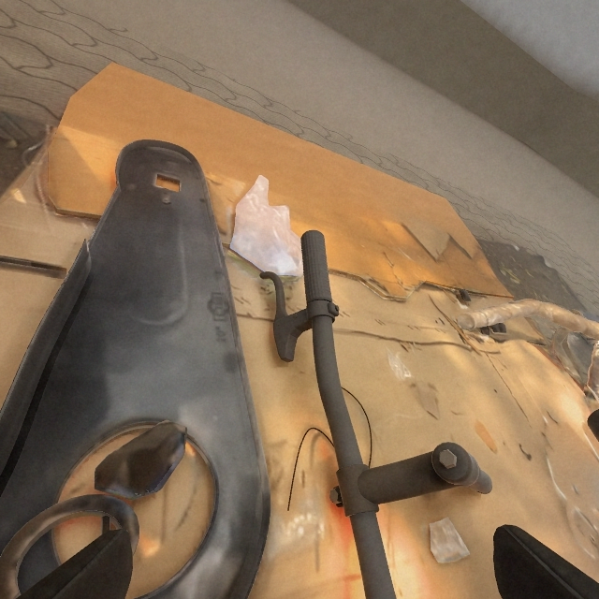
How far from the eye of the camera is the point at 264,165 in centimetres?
74.2

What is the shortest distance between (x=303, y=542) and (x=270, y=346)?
0.20m

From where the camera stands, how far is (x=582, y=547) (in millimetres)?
434

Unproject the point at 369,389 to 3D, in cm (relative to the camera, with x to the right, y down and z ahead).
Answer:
(9.5, 12.3, 44.8)

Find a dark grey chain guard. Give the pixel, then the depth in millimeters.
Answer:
(165,317), 362 millimeters

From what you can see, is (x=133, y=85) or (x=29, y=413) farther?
(x=133, y=85)

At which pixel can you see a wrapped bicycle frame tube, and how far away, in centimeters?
[566, 321], 68.7 centimeters

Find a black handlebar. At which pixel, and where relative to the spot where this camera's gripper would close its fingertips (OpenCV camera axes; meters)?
(357, 500), offset (0.048, 0.117, 0.211)

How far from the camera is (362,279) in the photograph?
0.61 meters

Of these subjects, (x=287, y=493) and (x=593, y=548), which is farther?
(x=593, y=548)

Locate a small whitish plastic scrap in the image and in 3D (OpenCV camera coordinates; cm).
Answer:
(445, 540), at (15.4, 25.4, 34.7)

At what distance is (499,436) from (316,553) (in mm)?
361

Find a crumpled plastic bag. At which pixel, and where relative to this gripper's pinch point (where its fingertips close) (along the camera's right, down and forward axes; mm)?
[263, 242], offset (-57, -146, 410)

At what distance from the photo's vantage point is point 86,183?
0.45 m

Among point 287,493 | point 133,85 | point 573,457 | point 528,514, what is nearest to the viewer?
point 287,493

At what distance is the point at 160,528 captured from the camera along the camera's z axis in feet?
0.83

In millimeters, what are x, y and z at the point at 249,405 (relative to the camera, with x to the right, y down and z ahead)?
(-50, 107, 332)

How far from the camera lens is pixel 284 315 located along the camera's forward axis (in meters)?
0.41

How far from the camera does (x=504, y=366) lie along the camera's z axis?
65.2 centimetres

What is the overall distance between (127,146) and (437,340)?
2.021 feet

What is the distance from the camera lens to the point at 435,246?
0.89 metres

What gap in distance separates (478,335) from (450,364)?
0.539 ft
